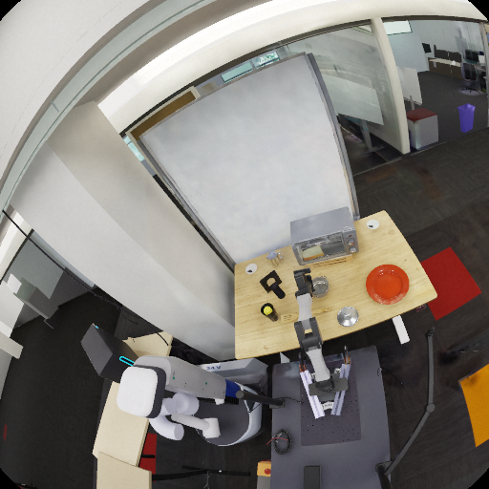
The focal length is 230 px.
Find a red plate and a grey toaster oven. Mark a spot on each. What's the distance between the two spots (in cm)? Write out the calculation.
Red plate: pixel (386, 281), depth ≈ 110.8 cm
Grey toaster oven: pixel (327, 241), depth ≈ 118.3 cm
Difference across the image ≈ 42.0 cm
Depth difference = 118.3 - 110.8 = 7.5 cm
Straight-line distance = sqrt(difference across the image^2 + depth difference^2) = sqrt(42.0^2 + 7.5^2) = 42.7 cm
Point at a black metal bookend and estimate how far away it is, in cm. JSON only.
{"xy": [274, 287], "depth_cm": 146.0}
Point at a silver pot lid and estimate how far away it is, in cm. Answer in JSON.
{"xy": [344, 317], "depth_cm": 110.3}
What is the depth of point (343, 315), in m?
1.11
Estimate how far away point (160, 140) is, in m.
1.14
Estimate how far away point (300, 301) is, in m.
0.98
